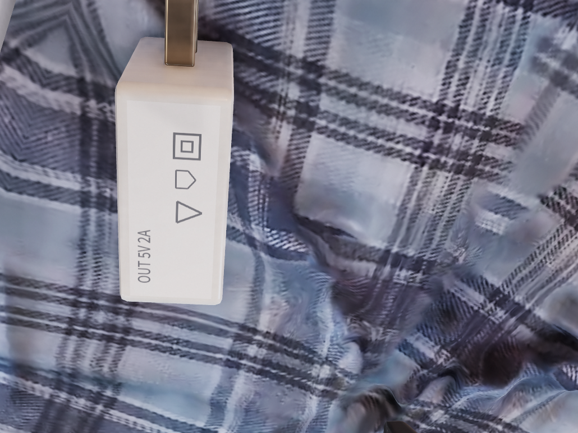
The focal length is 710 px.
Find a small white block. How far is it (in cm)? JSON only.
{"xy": [173, 230], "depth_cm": 15.0}
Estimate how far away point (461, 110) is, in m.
0.186
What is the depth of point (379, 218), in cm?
20.1
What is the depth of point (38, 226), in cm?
19.9
